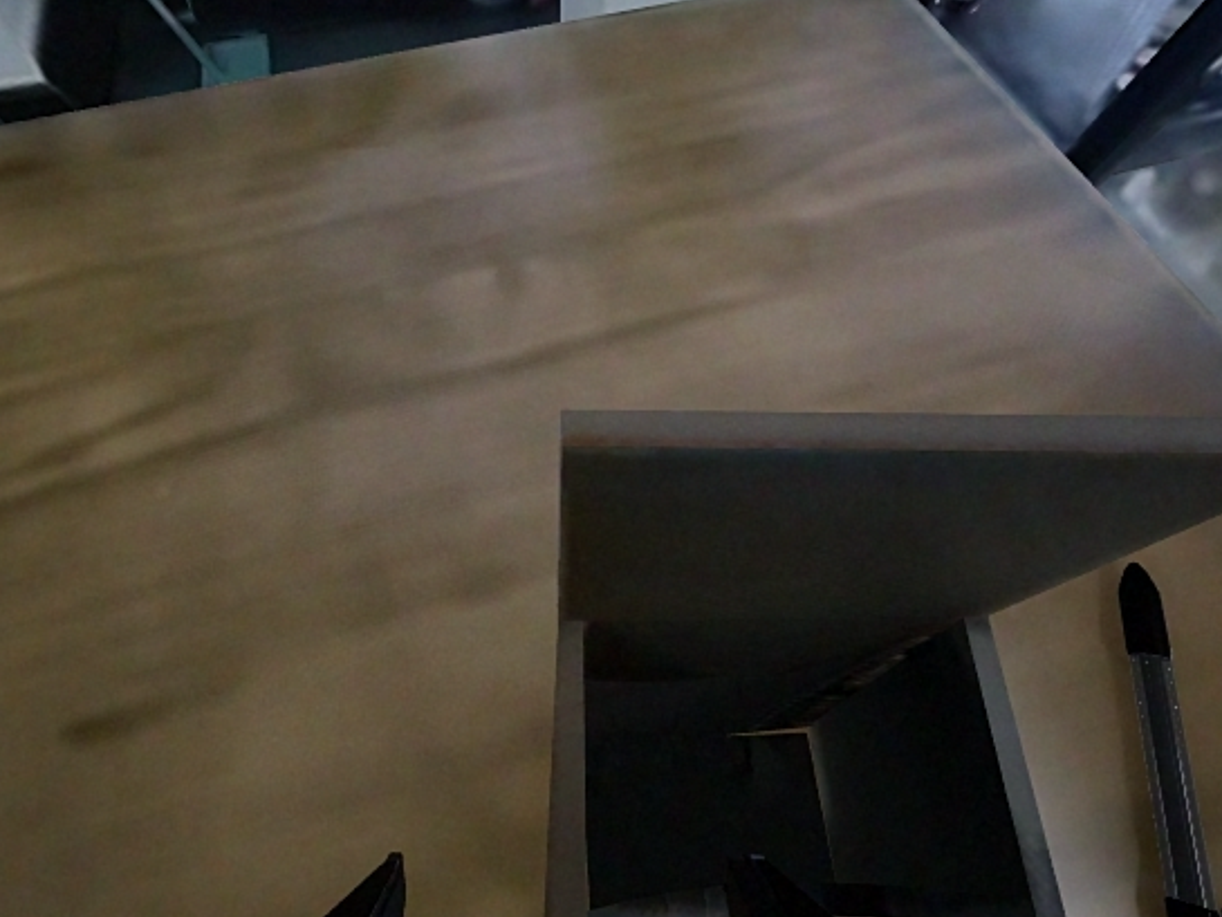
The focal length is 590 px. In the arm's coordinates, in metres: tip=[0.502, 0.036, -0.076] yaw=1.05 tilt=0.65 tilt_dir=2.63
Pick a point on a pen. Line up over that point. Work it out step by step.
Pen: at (1160, 738)
Where the gripper would land: (569, 840)
Gap right in the picture ≈ 0.179 m
Gap up in the picture ≈ 0.011 m
Picture right, in the arm's axes = (cos(yaw), sin(yaw)) = (cos(1.05), sin(1.05)) = (0.498, 0.867)
Picture up, in the arm's axes = (-sin(yaw), cos(yaw)) = (-0.867, 0.498)
Move = gap right * picture right + gap up * picture up = 0.179 * (0.498, 0.867) + 0.011 * (-0.867, 0.498) = (0.080, 0.161) m
New position = tip + move = (0.502, 0.036) + (0.080, 0.161) = (0.582, 0.197) m
Length of the move = sqrt(0.080^2 + 0.161^2) = 0.180 m
Lined up before moving (within 0.02 m)? 0.180 >= 0.02, so no
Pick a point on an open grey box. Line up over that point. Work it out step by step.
Open grey box: at (904, 689)
Where the gripper would land: (569, 840)
Gap right in the picture ≈ 0.074 m
Gap up in the picture ≈ 0.023 m
Picture right, in the arm's axes = (cos(yaw), sin(yaw)) = (cos(1.05), sin(1.05)) = (0.498, 0.867)
Picture up, in the arm's axes = (-sin(yaw), cos(yaw)) = (-0.867, 0.498)
Move = gap right * picture right + gap up * picture up = 0.074 * (0.498, 0.867) + 0.023 * (-0.867, 0.498) = (0.017, 0.076) m
New position = tip + move = (0.502, 0.036) + (0.017, 0.076) = (0.519, 0.112) m
Length of the move = sqrt(0.017^2 + 0.076^2) = 0.078 m
Lined up before moving (within 0.02 m)? 0.078 >= 0.02, so no
